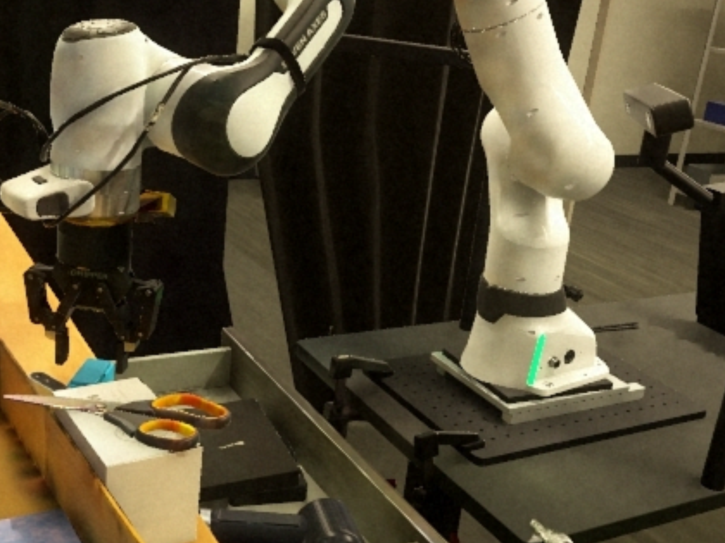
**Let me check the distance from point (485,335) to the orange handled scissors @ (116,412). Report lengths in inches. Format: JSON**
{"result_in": 28}

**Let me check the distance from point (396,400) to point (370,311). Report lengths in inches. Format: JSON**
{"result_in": 56}

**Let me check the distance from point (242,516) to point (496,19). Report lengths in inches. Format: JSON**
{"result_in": 26}

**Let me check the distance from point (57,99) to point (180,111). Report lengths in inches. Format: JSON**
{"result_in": 4}

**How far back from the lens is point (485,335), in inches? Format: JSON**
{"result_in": 55}

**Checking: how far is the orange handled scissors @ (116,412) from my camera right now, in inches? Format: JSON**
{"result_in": 31}

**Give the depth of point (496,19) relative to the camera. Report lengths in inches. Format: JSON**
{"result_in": 48}

